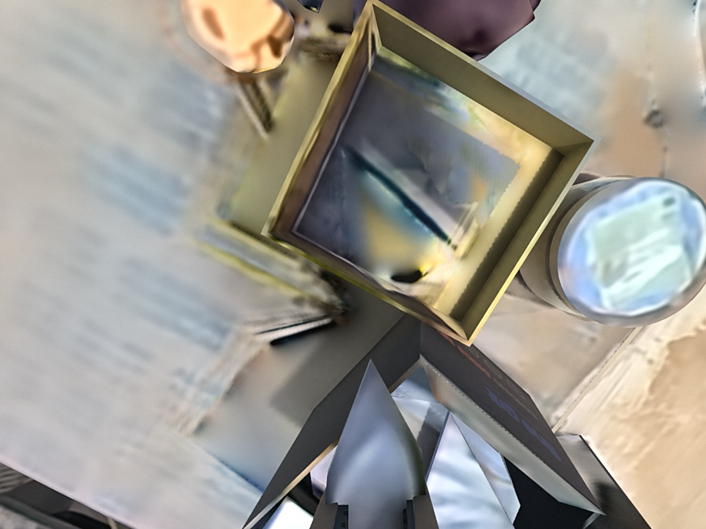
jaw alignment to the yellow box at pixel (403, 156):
13 mm right; 145 mm up
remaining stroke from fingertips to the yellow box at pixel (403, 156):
126 mm
